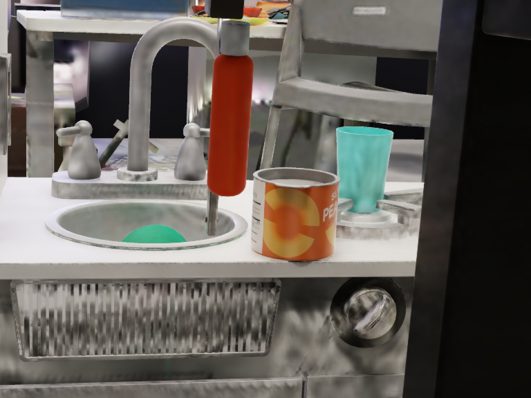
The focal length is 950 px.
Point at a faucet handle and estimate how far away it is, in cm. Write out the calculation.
Position in the image: (188, 152)
Opposite edges: (189, 180), (194, 123)
Size in the image = sqrt((194 - 189)**2 + (180 - 123)**2) = 57 px
Real size ~ 5.5 cm
Distance from the camera = focal length * real size / size in the image = 950 * 5.5 / 57 = 91.7 cm
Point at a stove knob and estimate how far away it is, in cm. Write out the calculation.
Position in the image: (365, 319)
Opposite edges: (351, 293), (388, 330)
Size in the image = sqrt((388 - 351)**2 + (330 - 293)**2) = 52 px
Real size ~ 4.1 cm
Distance from the camera = focal length * real size / size in the image = 950 * 4.1 / 52 = 74.9 cm
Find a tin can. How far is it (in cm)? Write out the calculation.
Position in the image: (282, 225)
Opposite edges: (251, 218), (336, 222)
Size in the image = sqrt((336 - 251)**2 + (222 - 218)**2) = 85 px
Real size ~ 6.3 cm
Distance from the camera = focal length * real size / size in the image = 950 * 6.3 / 85 = 70.4 cm
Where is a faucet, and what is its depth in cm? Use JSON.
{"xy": [140, 70], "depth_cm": 86.7}
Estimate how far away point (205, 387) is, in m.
0.710
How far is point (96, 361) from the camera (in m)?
0.695
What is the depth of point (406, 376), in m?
0.512
